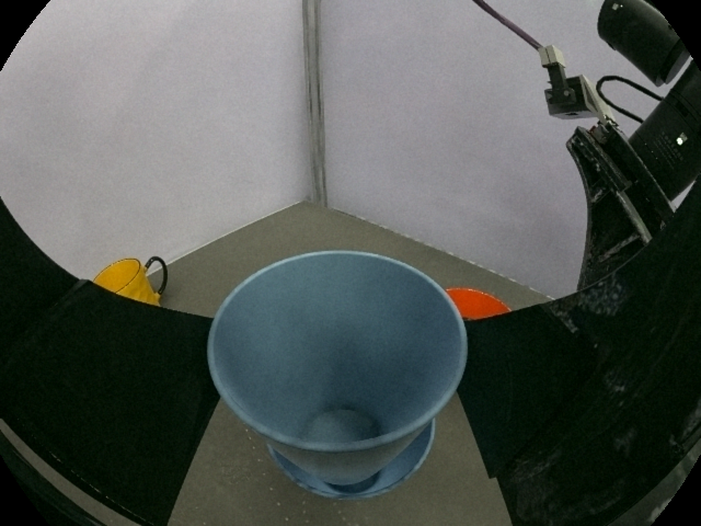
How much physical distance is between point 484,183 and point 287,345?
447 millimetres

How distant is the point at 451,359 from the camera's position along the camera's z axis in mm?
76

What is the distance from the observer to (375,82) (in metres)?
0.467

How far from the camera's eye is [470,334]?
0.249ft

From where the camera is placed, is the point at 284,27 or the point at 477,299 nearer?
the point at 477,299

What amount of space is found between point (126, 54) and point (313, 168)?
1.653 ft

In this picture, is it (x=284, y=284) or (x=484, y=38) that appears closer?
(x=284, y=284)

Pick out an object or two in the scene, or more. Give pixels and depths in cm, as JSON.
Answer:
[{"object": "blue tall cup", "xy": [344, 398], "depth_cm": 16.1}]

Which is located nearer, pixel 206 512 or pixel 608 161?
pixel 608 161

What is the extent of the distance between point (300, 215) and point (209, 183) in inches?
8.21

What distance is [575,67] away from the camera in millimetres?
233

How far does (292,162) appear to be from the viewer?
24.18 inches

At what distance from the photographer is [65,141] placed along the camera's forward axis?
22.4cm

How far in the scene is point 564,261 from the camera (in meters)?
0.386

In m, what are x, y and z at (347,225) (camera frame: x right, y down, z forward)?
(-0.005, -0.076, 0.549)

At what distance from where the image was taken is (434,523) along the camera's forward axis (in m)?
0.144

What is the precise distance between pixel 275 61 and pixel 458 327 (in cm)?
61.0

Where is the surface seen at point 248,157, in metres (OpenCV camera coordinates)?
(-0.213, -0.220, 0.517)
